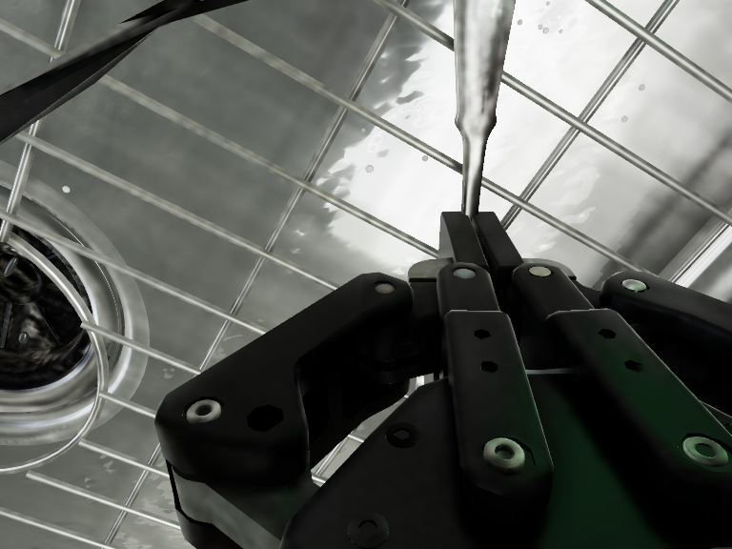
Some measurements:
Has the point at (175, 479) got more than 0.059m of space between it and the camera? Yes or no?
yes
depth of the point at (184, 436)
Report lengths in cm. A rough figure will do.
~8cm
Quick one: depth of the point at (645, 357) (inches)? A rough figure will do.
~4in
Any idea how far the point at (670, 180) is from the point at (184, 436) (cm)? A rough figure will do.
~15cm
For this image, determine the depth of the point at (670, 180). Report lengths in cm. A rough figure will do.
~17cm
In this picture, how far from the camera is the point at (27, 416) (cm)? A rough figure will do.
~26cm
